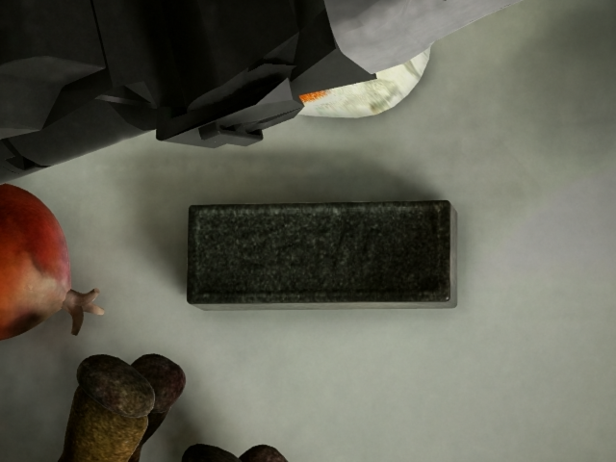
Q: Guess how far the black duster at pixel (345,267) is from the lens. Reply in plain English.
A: That's 1.033 metres.
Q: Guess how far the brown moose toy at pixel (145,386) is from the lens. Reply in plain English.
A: That's 0.996 metres.
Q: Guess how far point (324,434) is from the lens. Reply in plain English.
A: That's 1.056 metres.
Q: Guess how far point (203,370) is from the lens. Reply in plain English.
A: That's 1.071 metres.
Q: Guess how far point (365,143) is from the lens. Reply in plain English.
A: That's 1.073 metres.
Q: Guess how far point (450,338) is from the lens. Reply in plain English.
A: That's 1.052 metres.
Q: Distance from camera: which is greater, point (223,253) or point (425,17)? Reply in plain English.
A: Point (223,253) is deeper.
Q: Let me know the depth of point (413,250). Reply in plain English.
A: 1.029 metres or so.
